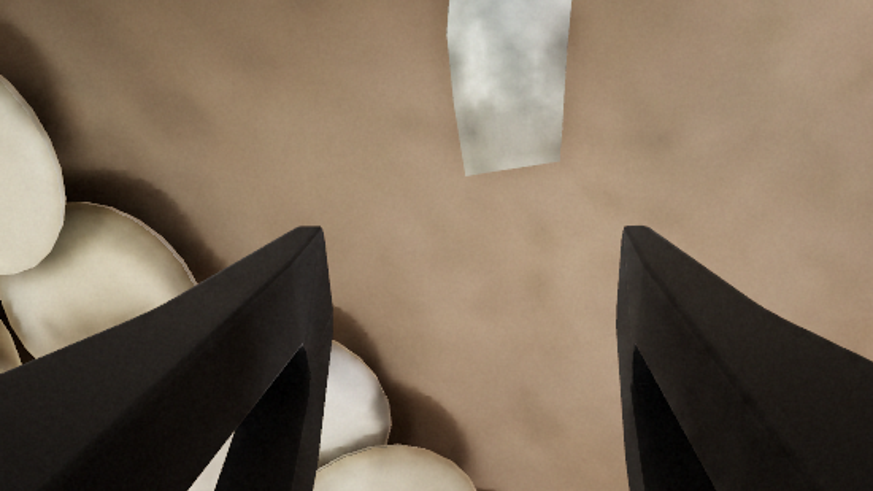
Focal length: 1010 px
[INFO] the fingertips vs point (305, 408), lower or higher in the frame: higher
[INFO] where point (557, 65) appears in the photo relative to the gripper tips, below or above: above
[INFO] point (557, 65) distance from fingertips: 5.8 cm
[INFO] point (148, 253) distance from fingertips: 8.0 cm
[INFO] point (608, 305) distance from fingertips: 8.2 cm
